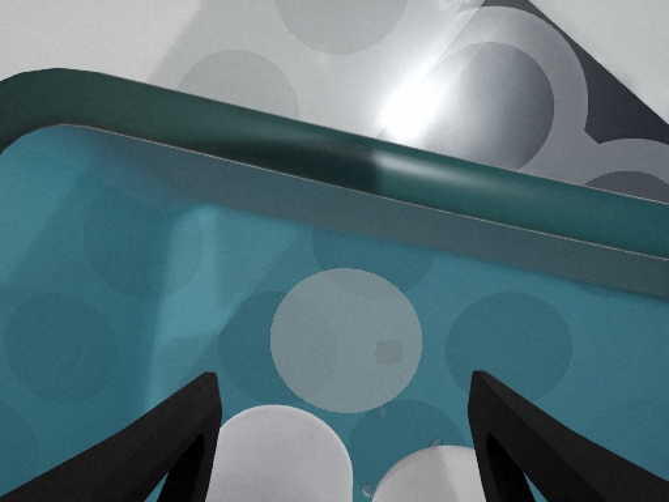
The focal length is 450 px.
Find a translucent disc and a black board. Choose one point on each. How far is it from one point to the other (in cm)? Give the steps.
Translucent disc: pixel (318, 352), depth: about 18.3 cm
Black board: pixel (605, 97), depth: about 16.7 cm
Offset in the image plane: about 14.7 cm
Depth offset = 18.3 - 16.7 = 1.6 cm
Straight-line distance = sqrt(offset in the image plane^2 + depth offset^2) = sqrt(14.7^2 + 1.6^2) = 14.8 cm
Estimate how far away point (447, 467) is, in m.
0.182
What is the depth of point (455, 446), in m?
0.189
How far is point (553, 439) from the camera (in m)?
0.074
